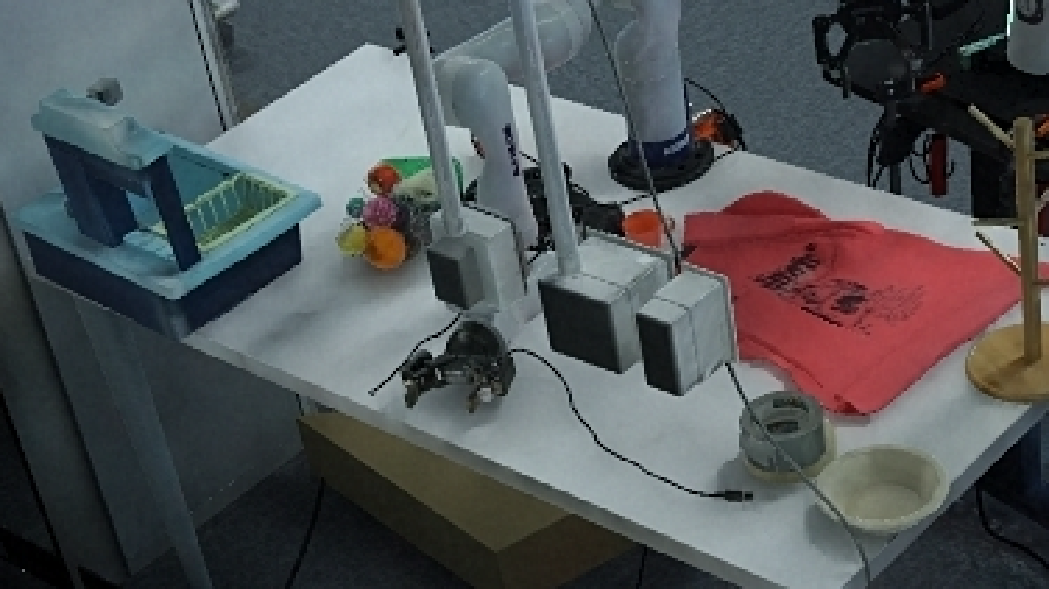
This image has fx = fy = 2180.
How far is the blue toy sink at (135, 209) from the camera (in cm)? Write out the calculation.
True size ≈ 34.6 cm
Edge pixels: (53, 162), (266, 284)
Size in pixels = sqrt((266 - 53)^2 + (284 - 162)^2) = 245 px
Distance from the camera = focal length * true size / size in pixels = 2180 * 34.6 / 245 = 307.9 cm
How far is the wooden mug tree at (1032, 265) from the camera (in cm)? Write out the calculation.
True size ≈ 32.8 cm
Edge pixels: (1031, 404), (1034, 142)
Size in pixels = sqrt((1034 - 1031)^2 + (404 - 142)^2) = 262 px
Distance from the camera = focal length * true size / size in pixels = 2180 * 32.8 / 262 = 272.9 cm
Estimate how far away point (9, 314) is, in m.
3.52
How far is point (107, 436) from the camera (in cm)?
378.0
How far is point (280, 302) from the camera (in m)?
3.19
